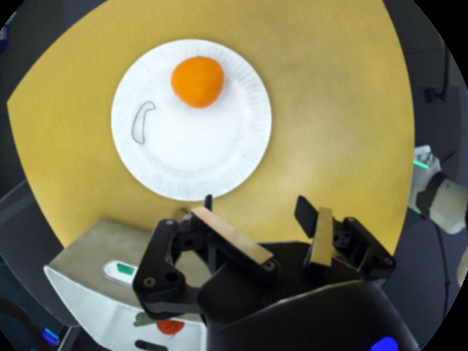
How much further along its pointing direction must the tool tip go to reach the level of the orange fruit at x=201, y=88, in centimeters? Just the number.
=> 3.8
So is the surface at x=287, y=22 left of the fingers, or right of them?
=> right
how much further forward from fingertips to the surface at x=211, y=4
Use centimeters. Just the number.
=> 9.9
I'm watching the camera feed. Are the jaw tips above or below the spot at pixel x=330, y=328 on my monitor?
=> above
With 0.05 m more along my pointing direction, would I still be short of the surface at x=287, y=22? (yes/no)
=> yes
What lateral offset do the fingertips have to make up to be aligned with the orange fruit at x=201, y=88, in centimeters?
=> 5.2 to the left
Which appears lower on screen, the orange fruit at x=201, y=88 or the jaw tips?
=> the jaw tips
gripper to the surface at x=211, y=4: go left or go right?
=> left
